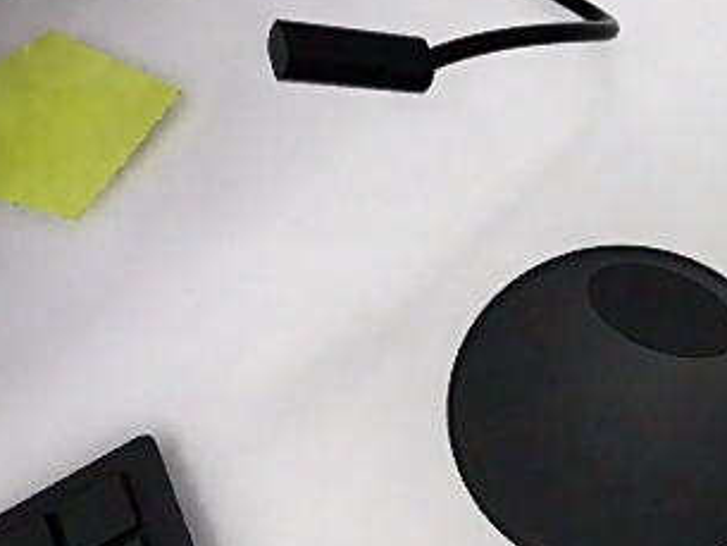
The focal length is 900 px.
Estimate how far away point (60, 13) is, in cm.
32.9
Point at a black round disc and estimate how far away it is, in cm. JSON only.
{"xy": [620, 454], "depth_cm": 23.0}
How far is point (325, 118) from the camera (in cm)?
28.8
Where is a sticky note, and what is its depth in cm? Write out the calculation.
Pixel: (3, 137)
Edges: (20, 204), (92, 50)
Apparent span = √((92 − 20)² + (204 − 50)²) = 170 px
True span ≈ 6.0 cm
Distance = focal length × true span ÷ apparent span = 900 × 6.0 ÷ 170 = 31.8 cm
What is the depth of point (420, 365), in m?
0.25
